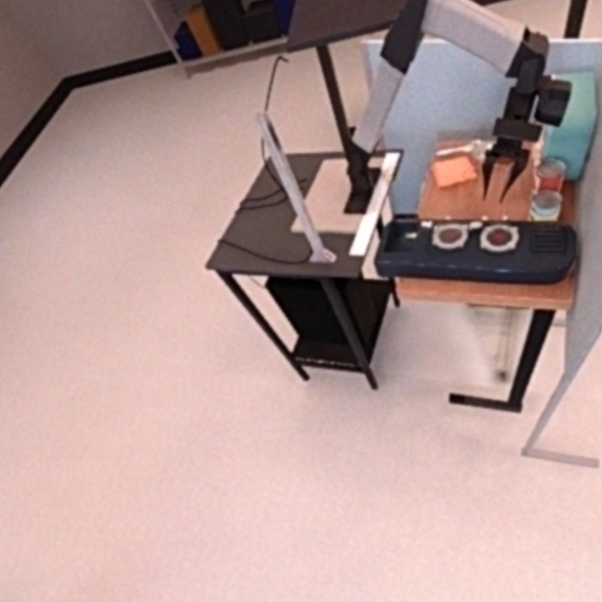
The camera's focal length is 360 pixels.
[request] Could you figure out which of the spot at pixel (x=578, y=160) and the spot at pixel (x=347, y=507) is farther away?
[reply] the spot at pixel (x=347, y=507)
[request] So which is further, the spot at pixel (x=267, y=544) or the spot at pixel (x=518, y=553)?
[reply] the spot at pixel (x=267, y=544)
[request] Depth check: is the spot at pixel (x=409, y=601) in front of the spot at pixel (x=451, y=445) from the camera's point of view? (Y/N)
[reply] Y
[request] Where along the depth axis is the dark toy stove at (x=403, y=243), counting from the camera?
[reply] 0.930 metres
[request] I'm wondering how far the spot at pixel (x=518, y=553) is from the dark toy stove at (x=403, y=243).
[reply] 1.046 metres
[request] The spot at pixel (x=451, y=445) is how far from the spot at pixel (x=578, y=160)?
[reply] 0.964 metres
[request] How far into the scene is the spot at pixel (x=480, y=585), counting from the camera?
[reply] 0.852 metres
